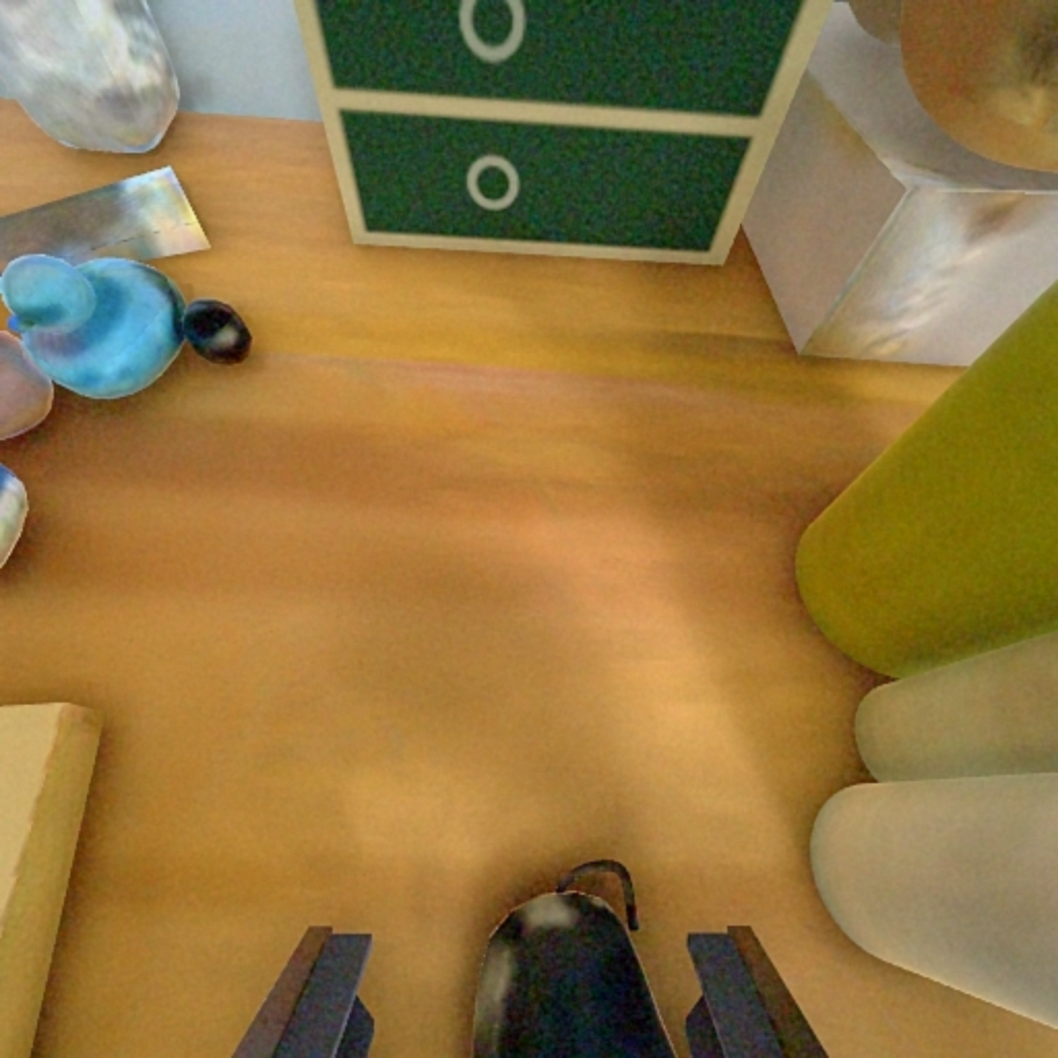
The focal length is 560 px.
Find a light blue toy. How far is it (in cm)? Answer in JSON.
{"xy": [56, 308], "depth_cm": 16.5}
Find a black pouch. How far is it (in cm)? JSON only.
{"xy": [536, 1001], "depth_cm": 11.3}
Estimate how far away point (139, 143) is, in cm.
24.3
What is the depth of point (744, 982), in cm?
9.1
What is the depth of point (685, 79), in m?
0.180
